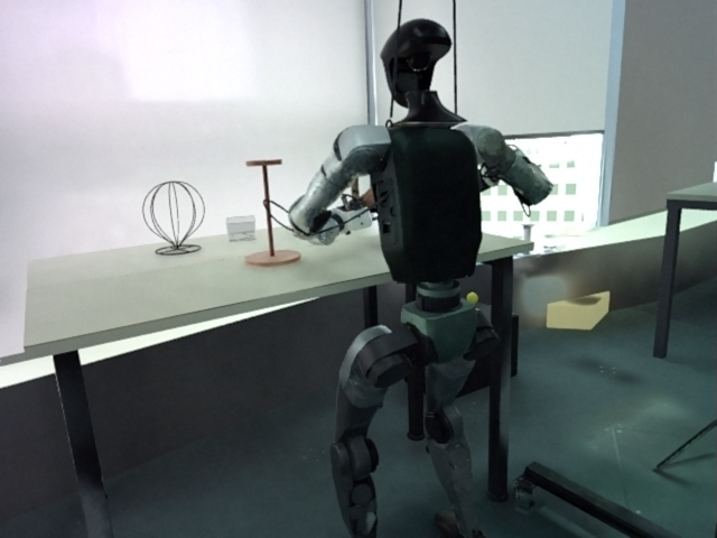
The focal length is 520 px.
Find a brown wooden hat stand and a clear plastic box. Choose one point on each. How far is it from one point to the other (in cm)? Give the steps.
Brown wooden hat stand: at (263, 262), depth: about 127.3 cm
Clear plastic box: at (239, 233), depth: about 162.8 cm
Gap in the image plane: about 17.1 cm
Depth gap = 162.8 - 127.3 = 35.5 cm
Straight-line distance = sqrt(gap in the image plane^2 + depth gap^2) = sqrt(17.1^2 + 35.5^2) = 39.4 cm
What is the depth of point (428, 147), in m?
0.94
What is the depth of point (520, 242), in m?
1.43
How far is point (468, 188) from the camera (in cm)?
98.9
